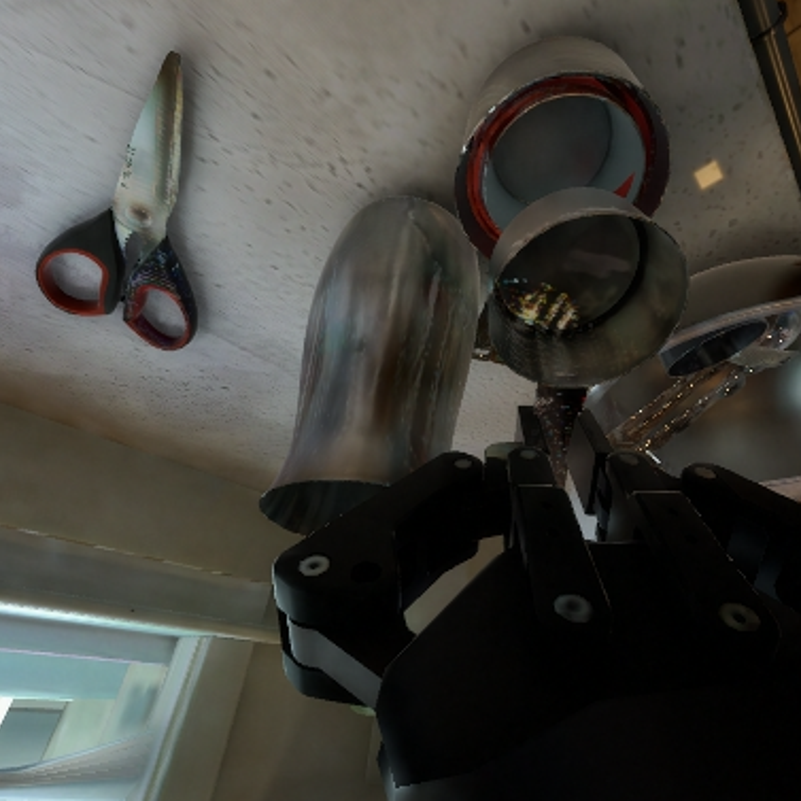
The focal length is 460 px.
Taken left-right from the claw, the scissors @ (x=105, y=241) are located 23.8 cm to the left.
Taken left-right from the claw, the metal measuring spoons @ (x=629, y=425) is located 6.9 cm to the right.
Only counting the approach direction, the metal measuring spoons @ (x=629, y=425) is forward of the fingertip plane by 10.9 cm.
Along the tool axis, the scissors sit beyond the tool tip by 11.1 cm.
